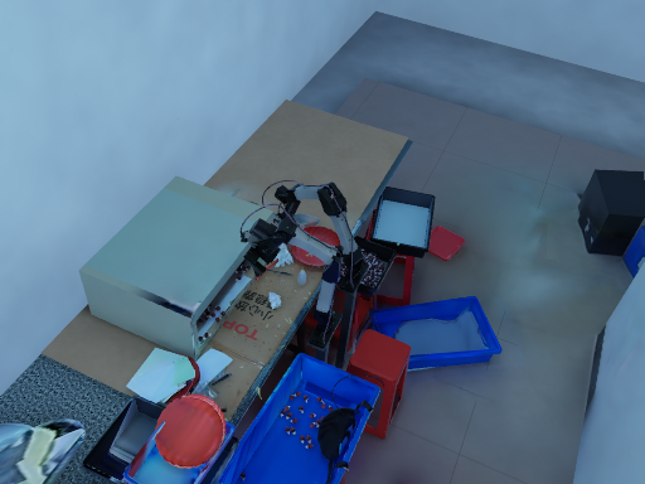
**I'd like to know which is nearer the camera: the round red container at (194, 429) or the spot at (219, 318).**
the round red container at (194, 429)

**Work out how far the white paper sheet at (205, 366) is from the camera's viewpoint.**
2.55 m

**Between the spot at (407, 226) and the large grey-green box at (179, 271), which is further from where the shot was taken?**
the spot at (407, 226)

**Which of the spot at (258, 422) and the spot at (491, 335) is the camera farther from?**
the spot at (491, 335)

